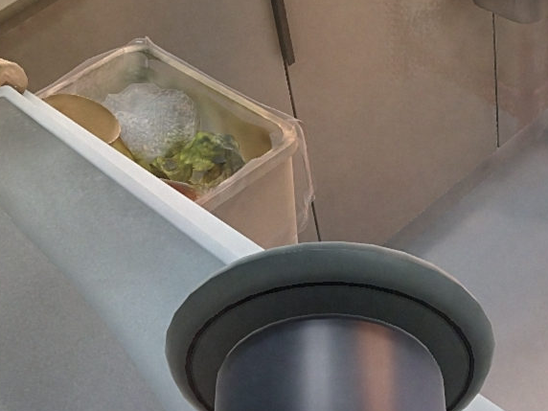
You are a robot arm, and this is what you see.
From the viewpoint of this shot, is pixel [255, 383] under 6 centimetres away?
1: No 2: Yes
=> 1
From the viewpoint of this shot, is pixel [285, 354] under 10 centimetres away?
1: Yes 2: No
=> 2
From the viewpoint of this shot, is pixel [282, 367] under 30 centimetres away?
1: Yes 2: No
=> 1
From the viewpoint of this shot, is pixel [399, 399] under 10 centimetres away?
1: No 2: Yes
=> 1
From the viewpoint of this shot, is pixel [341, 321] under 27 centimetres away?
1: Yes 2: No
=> 1
